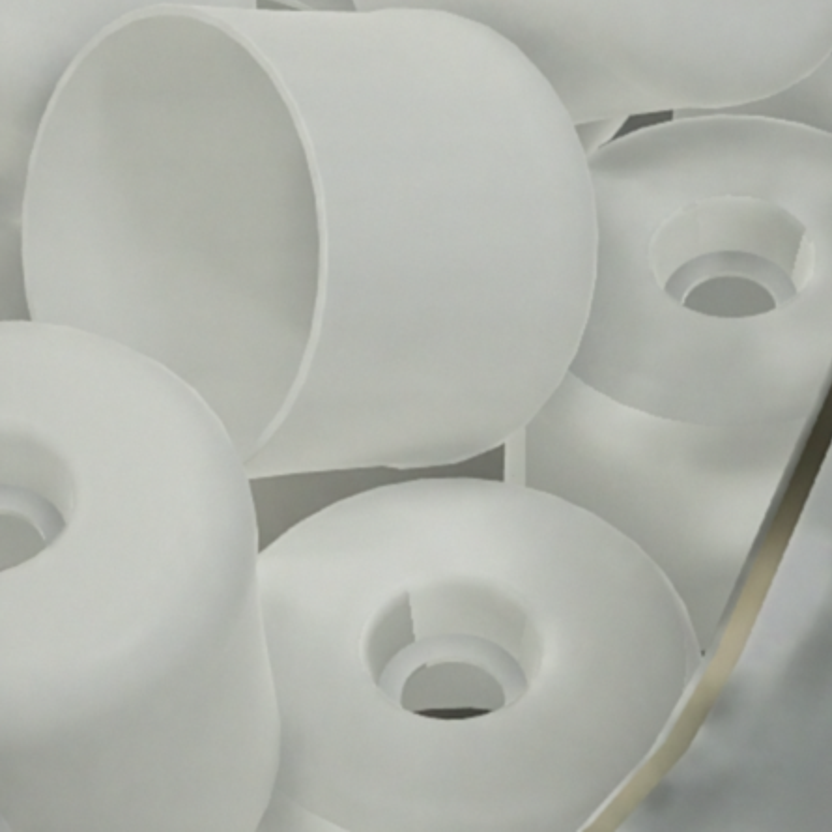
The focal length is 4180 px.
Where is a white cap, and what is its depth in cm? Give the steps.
Pixel: (171, 199)
Edges: (22, 237), (596, 247)
Size in pixels = sqrt((596 - 22)^2 + (247 - 237)^2) = 574 px
Actual size ≈ 7.2 cm
Distance from the camera = focal length * actual size / size in pixels = 4180 * 7.2 / 574 = 52.4 cm
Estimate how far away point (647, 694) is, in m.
0.489
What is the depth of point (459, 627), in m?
0.504
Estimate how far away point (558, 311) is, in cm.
50.5
